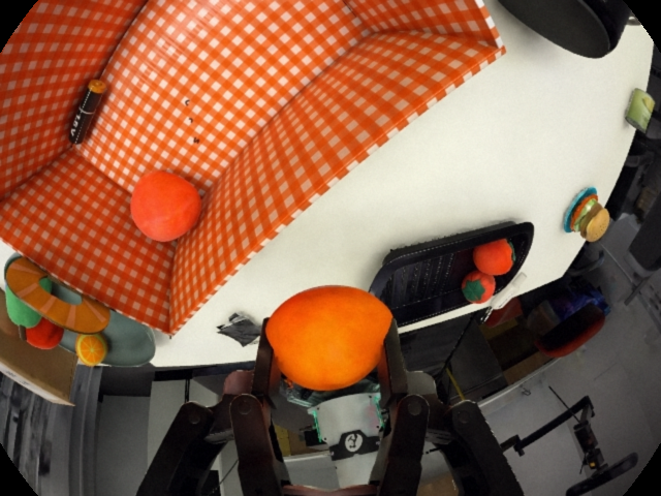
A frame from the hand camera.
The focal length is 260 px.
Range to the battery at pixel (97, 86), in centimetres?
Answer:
About 10.2 cm.
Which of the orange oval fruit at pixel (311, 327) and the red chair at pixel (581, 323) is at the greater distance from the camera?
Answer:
The red chair.
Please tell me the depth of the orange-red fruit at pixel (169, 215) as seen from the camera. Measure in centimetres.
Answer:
About 14.5 cm.
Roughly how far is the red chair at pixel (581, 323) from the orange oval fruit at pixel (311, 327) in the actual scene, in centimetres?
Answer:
About 146.6 cm.
